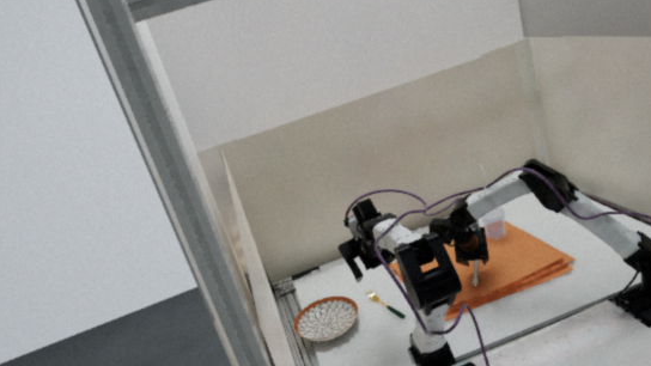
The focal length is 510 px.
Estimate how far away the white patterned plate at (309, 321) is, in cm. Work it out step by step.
Physical span ≈ 20.3 cm
Opposite edges: (294, 329), (357, 308)
Apparent span = √((357 - 294)² + (329 - 308)²) = 66 px
Depth = focal length · physical span / apparent span = 510 · 20.3 / 66 = 156.9 cm
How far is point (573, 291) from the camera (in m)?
1.398
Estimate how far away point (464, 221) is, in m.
1.392
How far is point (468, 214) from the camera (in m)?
1.388
